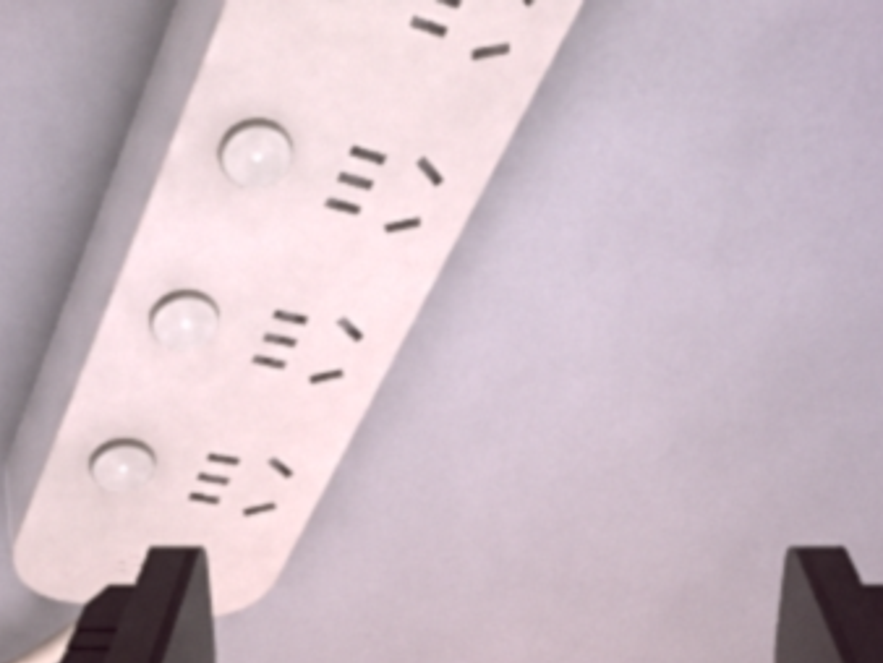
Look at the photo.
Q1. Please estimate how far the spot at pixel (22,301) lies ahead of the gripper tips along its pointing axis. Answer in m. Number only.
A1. 0.15

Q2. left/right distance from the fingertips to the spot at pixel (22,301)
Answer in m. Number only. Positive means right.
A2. -0.11

